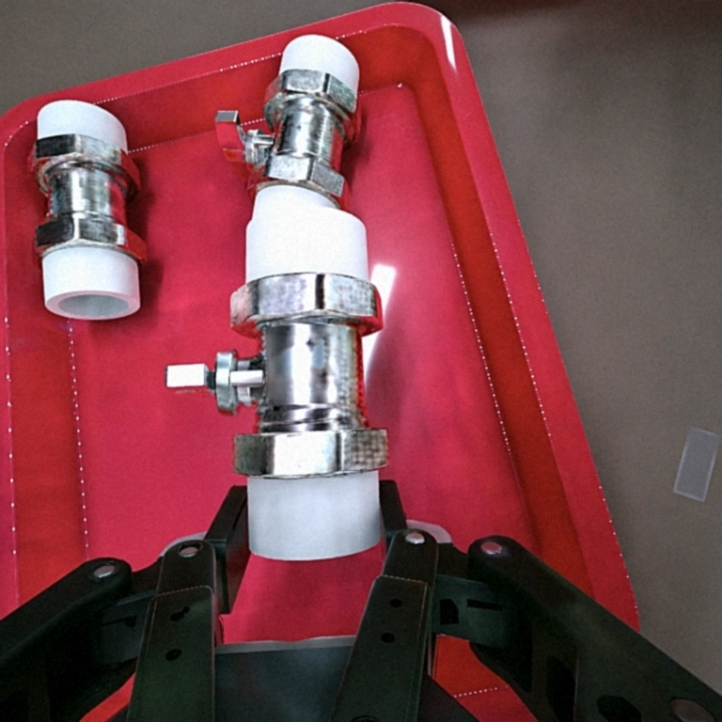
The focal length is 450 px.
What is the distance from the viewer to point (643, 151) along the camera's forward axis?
241mm

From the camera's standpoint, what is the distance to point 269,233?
5.39 inches

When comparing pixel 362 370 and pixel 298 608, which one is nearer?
pixel 362 370

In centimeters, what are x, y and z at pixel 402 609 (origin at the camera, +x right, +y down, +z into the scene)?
(0.8, 4.6, 8.4)

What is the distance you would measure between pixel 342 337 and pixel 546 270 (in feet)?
0.476

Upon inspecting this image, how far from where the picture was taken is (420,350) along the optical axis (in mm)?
229

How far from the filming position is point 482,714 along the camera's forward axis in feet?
0.559

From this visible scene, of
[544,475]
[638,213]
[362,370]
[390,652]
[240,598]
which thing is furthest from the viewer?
[638,213]

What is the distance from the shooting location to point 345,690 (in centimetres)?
6.7

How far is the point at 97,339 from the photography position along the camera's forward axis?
0.247 metres

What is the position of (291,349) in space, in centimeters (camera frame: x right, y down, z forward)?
(-2.0, -0.3, 13.3)

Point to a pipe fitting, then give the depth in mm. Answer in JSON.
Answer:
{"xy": [304, 306], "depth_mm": 127}

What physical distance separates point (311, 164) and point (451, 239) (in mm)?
82

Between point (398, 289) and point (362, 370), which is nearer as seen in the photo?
point (362, 370)

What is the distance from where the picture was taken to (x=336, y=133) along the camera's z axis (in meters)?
0.221

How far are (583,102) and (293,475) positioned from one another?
258mm

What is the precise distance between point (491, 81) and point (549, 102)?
35 millimetres

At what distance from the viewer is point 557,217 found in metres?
0.239
